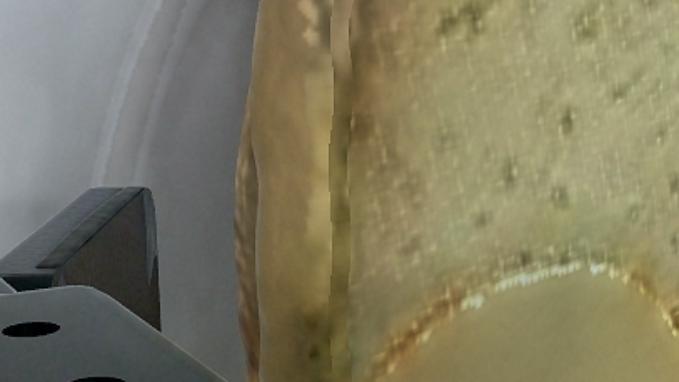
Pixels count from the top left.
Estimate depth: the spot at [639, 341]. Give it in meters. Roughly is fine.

That's 0.19 m.

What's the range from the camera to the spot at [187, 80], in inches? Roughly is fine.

Approximately 8 in.

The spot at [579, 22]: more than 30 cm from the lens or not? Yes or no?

No.

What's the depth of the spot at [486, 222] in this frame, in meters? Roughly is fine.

It's 0.16 m away.

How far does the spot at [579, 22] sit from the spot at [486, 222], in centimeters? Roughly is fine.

Roughly 3 cm in a straight line.

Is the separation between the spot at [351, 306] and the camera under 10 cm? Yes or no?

No.

